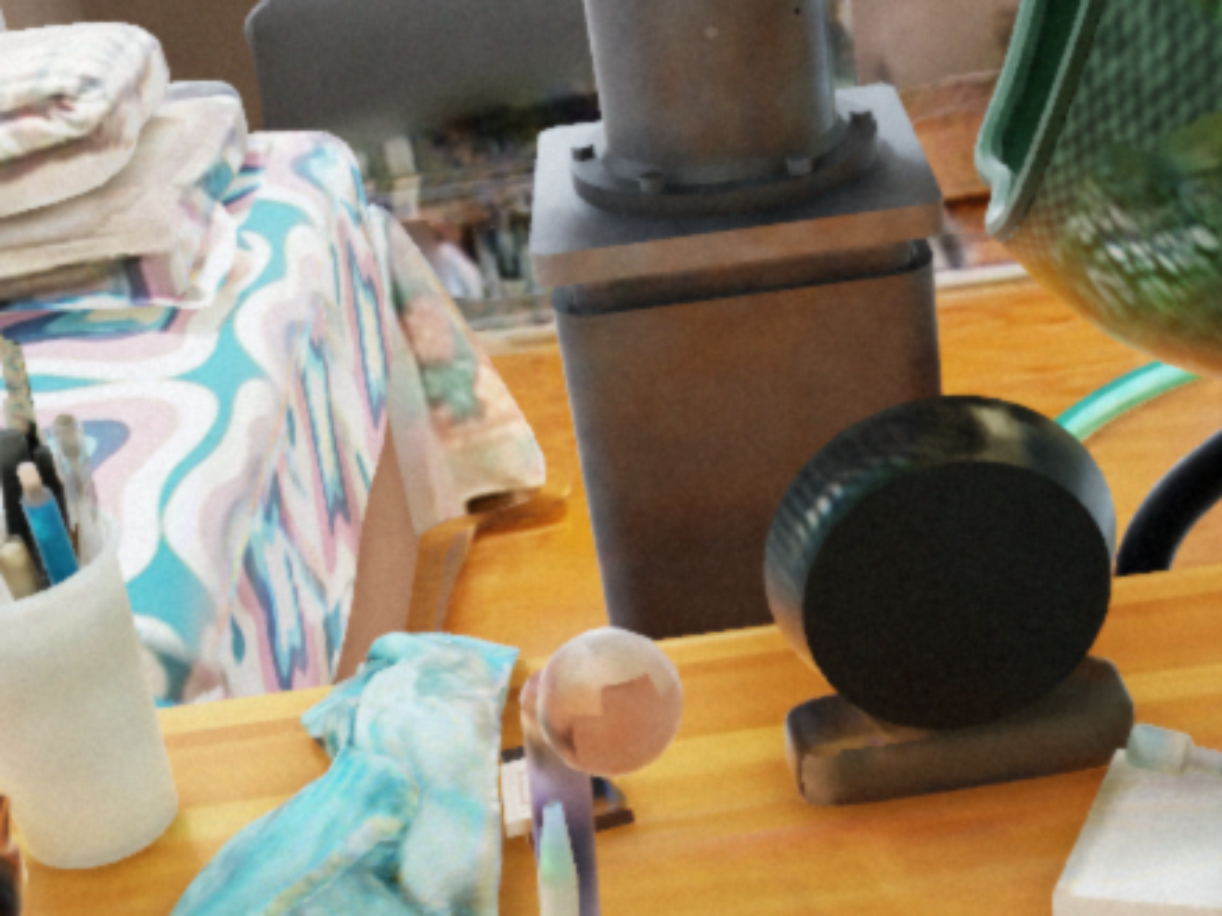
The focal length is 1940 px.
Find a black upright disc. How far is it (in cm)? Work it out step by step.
Location: (945, 577)
Endpoints: (774, 615), (1112, 575)
Size in pixels = sqrt((1112 - 774)**2 + (615 - 575)**2) = 340 px
Actual size ~ 10.5 cm
Depth = focal length * actual size / size in pixels = 1940 * 10.5 / 340 = 59.9 cm
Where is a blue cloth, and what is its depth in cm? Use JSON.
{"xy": [382, 831], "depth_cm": 62.0}
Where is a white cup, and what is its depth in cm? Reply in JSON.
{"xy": [104, 789], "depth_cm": 64.0}
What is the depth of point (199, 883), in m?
0.63
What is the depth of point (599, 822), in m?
0.64
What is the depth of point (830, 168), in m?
0.80
